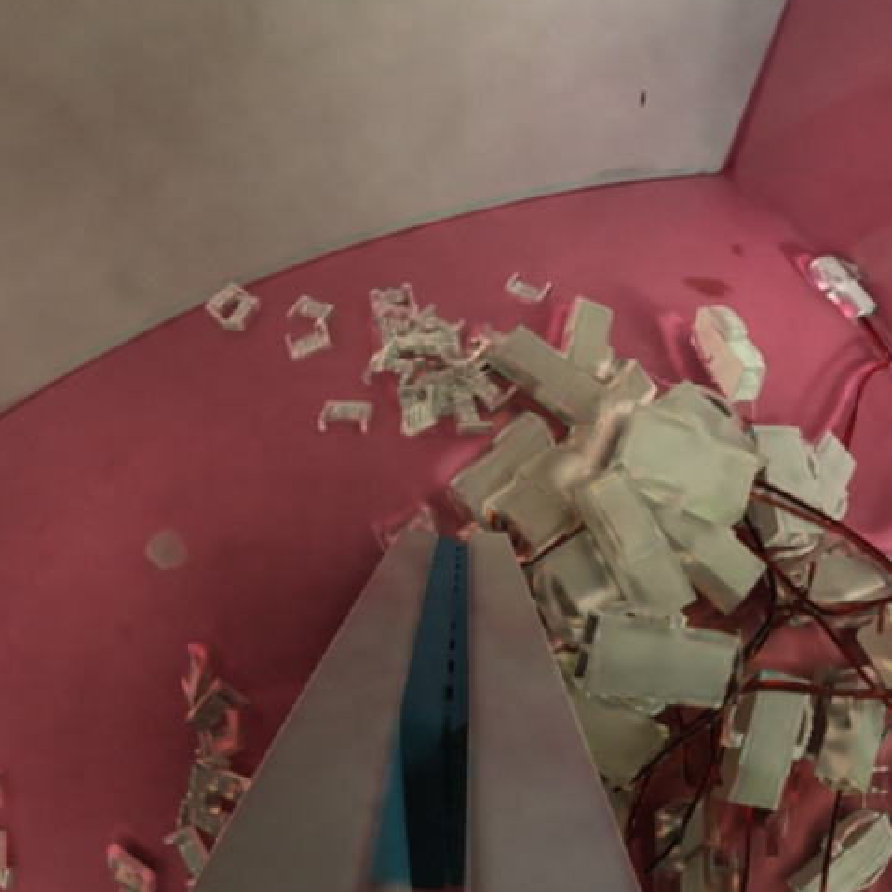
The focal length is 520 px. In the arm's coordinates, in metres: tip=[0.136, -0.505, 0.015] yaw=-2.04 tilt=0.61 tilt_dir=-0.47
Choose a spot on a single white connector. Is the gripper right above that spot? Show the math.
Single white connector: pixel (853, 295)
Going straight down, the gripper lands at: (453, 619)
Gap right in the picture ≈ 0.138 m
Gap up in the picture ≈ 0.107 m
Picture right, in the arm's axes = (cos(yaw), sin(yaw)) = (cos(-2.04), sin(-2.04)) = (-0.452, -0.892)
Picture up, in the arm's axes = (-sin(yaw), cos(yaw)) = (0.892, -0.452)
Move = gap right · picture right + gap up · picture up = 0.138 · (-0.452, -0.892) + 0.107 · (0.892, -0.452) = (0.033, -0.171) m
New position = tip + move = (0.136, -0.505) + (0.033, -0.171) = (0.169, -0.676) m
Length of the move = √(0.033² + (-0.171)²) = 0.174 m
Lined up (within 0.02 m)? 0.174 ≥ 0.02, so no
